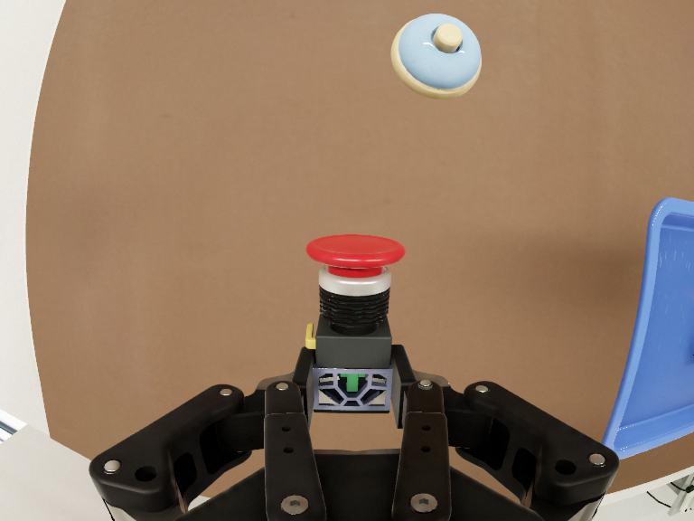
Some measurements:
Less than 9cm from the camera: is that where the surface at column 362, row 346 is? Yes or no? no
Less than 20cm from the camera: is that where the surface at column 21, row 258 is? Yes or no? no
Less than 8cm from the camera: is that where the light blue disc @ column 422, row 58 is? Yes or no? no
